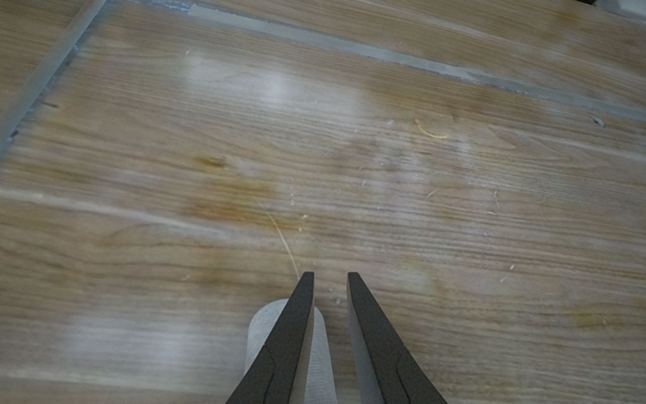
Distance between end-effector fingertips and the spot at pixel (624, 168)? 17.0 in
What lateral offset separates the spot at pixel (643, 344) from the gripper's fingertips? Right by 11.2 in
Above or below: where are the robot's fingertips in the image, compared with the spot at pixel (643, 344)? Above
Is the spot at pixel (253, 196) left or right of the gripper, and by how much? Left by 2.5 in
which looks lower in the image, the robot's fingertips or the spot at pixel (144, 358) The spot at pixel (144, 358)
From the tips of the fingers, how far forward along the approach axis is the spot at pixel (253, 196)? 4.7 in
